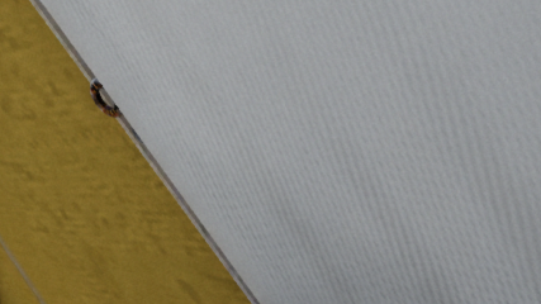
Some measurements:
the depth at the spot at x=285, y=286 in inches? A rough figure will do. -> ~4 inches
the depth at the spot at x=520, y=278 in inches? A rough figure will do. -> ~3 inches
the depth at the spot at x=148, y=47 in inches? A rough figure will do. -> ~4 inches
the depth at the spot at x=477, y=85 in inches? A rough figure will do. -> ~3 inches
